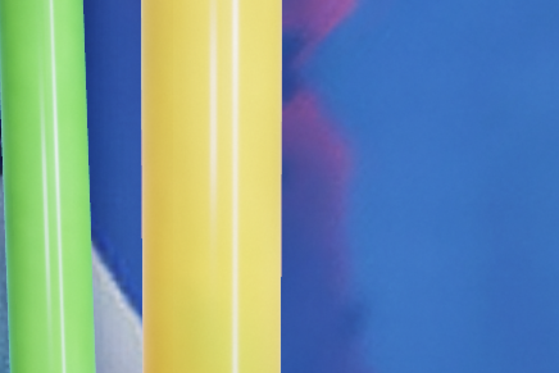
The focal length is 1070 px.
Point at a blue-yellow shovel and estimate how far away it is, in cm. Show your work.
Pixel: (192, 218)
Edge pixels: (142, 275), (280, 275)
Span in the image = 280 - 142 = 138 px
Physical span ~ 1.8 cm
Distance = focal length * physical span / span in the image = 1070 * 1.8 / 138 = 14.0 cm
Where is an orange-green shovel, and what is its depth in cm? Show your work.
Pixel: (28, 98)
Edge pixels: (5, 225), (90, 222)
Span in the image = sqrt((90 - 5)**2 + (225 - 222)**2) = 85 px
Physical span ~ 1.9 cm
Distance = focal length * physical span / span in the image = 1070 * 1.9 / 85 = 23.9 cm
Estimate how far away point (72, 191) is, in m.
0.231
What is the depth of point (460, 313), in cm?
25.3
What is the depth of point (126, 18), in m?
0.252
